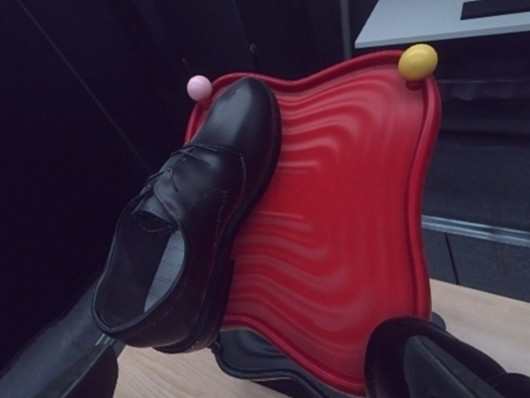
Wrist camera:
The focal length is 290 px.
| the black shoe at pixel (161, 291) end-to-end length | 25.5 cm |
